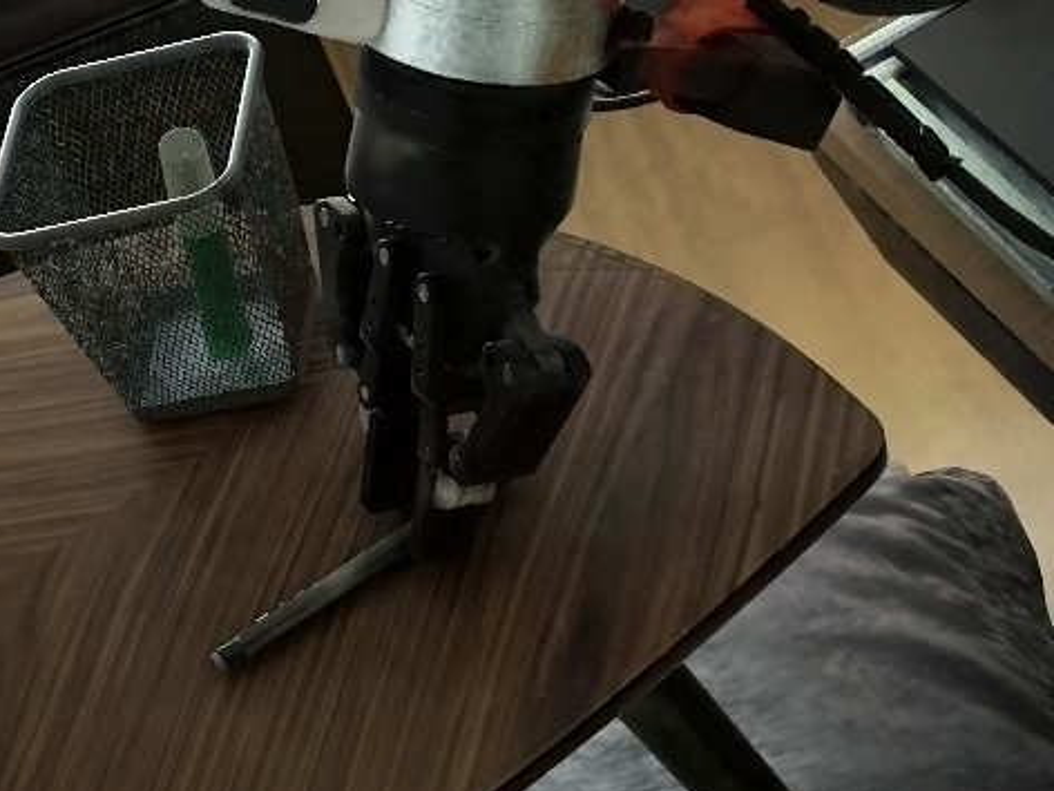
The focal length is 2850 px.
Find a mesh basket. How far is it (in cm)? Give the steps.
Location: (286, 311)
Endpoints: (102, 60), (187, 415)
Size in the image = √((187 - 102)² + (415 - 60)²) = 365 px
Real size ≈ 13.5 cm
Depth = focal length · real size / size in the image = 2850 · 13.5 / 365 = 105.4 cm
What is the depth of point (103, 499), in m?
1.049
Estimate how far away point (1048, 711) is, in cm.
151.2
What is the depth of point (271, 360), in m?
1.038
